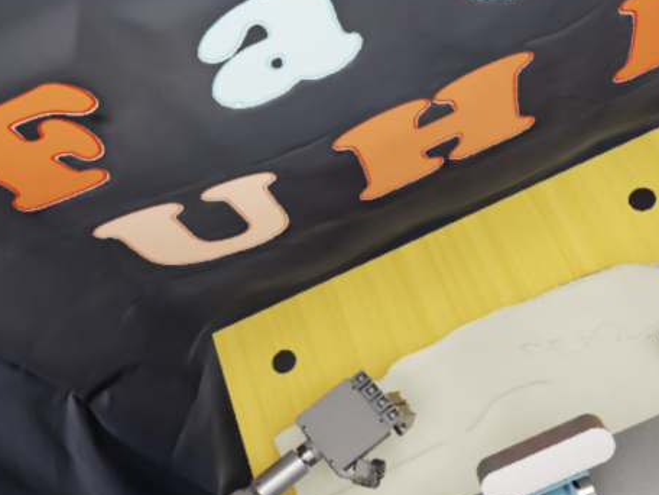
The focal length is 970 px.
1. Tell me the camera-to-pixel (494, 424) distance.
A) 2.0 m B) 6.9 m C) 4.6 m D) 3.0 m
A
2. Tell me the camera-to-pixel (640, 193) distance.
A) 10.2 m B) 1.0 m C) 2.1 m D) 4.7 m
C
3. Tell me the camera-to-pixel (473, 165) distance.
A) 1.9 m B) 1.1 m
A
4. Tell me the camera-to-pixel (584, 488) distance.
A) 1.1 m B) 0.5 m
A
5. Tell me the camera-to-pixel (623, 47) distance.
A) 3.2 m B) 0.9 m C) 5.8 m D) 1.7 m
D
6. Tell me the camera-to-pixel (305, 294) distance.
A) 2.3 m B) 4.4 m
A
